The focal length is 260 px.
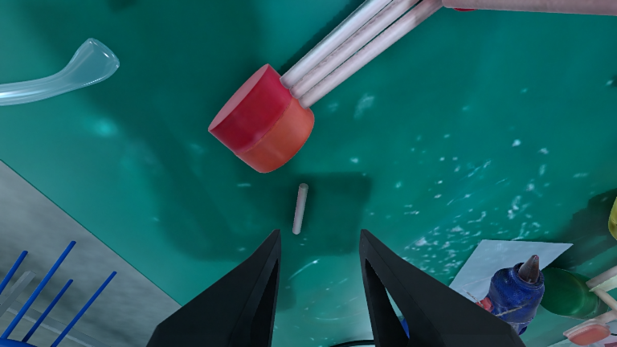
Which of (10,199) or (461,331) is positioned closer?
(461,331)

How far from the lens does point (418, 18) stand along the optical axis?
0.244ft

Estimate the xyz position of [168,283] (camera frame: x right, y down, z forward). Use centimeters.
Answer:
(-10.7, 8.3, 20.0)

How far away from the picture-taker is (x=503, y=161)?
13.5 cm

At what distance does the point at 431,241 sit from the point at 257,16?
0.541ft

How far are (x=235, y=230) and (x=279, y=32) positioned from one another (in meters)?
0.116

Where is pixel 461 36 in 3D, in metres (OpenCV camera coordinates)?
(0.057, -0.051, 0.097)

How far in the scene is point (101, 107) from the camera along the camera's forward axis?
11.1 centimetres

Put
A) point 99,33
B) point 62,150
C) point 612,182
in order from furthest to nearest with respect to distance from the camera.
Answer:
point 612,182 > point 62,150 > point 99,33

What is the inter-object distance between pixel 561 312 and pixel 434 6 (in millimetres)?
229

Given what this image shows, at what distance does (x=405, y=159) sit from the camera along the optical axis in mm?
132

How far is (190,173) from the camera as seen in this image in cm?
13.4

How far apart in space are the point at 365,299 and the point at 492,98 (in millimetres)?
182

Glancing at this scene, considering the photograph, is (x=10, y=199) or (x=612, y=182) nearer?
(x=612, y=182)

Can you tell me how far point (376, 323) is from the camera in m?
0.108

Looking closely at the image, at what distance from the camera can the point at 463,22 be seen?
9.4cm

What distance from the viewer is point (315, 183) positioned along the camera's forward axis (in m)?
0.141
